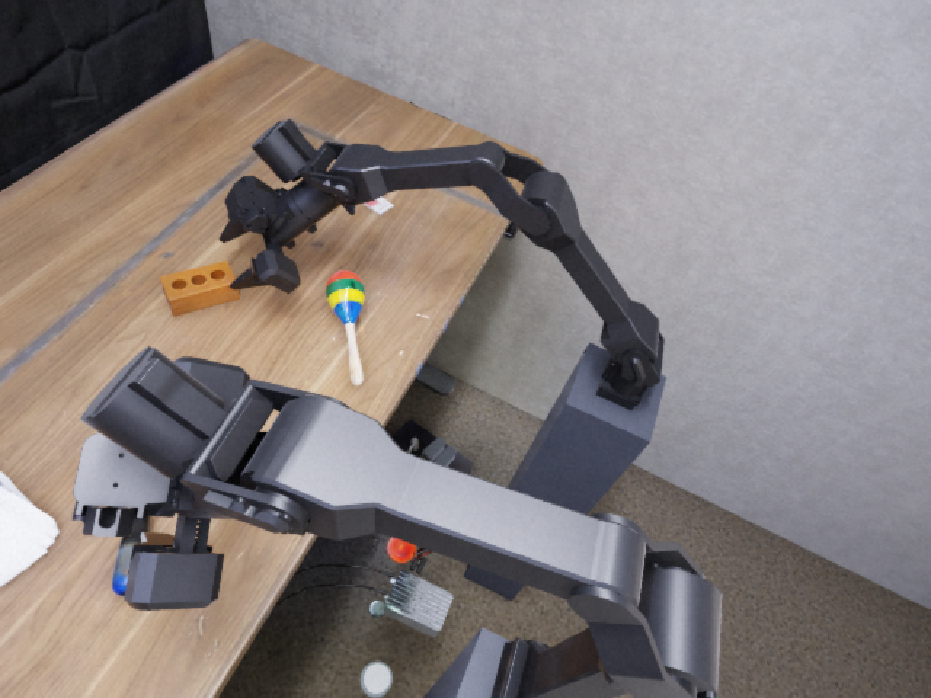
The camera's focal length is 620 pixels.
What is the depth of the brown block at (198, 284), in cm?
90.7
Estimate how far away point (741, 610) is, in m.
1.736
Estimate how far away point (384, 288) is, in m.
1.036
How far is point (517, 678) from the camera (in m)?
0.563
